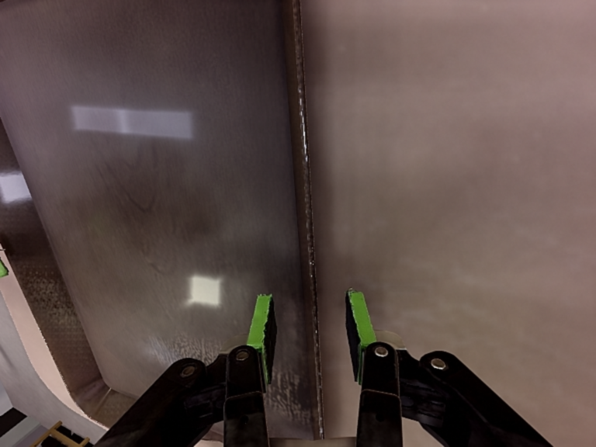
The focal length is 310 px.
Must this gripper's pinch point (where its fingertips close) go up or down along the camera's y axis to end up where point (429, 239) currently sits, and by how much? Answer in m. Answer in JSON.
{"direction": "up", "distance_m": 0.038}

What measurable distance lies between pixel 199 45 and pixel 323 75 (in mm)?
67

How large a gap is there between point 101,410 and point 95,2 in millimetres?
371

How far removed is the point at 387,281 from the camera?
167 millimetres

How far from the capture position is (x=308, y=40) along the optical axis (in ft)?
0.458

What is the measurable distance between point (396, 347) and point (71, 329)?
330 millimetres

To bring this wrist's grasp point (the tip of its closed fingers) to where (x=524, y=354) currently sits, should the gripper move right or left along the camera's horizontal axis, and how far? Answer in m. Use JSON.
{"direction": "right", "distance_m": 0.105}

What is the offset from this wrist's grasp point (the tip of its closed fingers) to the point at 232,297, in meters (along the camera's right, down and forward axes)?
(-0.052, 0.005, 0.050)

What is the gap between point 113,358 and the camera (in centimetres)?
31.3

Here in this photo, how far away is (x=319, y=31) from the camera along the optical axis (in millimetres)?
137

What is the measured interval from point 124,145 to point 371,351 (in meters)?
0.192

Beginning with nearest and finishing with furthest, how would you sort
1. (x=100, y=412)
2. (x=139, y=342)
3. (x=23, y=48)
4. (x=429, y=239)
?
(x=429, y=239)
(x=23, y=48)
(x=139, y=342)
(x=100, y=412)

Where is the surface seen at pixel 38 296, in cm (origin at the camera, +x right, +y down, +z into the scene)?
(-24.2, 6.8, 28.8)

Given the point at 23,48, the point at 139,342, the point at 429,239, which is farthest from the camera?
the point at 139,342

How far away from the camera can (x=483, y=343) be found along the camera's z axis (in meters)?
0.158

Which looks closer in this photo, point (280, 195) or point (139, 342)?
point (280, 195)

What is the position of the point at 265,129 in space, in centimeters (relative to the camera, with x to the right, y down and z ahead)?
(-1.6, -4.8, 15.9)

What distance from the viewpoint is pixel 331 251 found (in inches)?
6.85

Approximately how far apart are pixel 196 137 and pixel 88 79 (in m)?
0.086

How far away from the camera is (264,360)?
0.417 feet

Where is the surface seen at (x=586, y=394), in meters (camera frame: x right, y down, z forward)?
(0.137, 0.081, 0.147)

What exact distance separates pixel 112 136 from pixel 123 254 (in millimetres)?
93

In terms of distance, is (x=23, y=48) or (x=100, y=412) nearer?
(x=23, y=48)

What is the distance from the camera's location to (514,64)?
115 mm

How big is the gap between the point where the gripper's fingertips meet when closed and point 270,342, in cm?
3.2

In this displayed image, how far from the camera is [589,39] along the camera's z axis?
0.344 ft

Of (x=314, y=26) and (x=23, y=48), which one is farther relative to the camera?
(x=23, y=48)
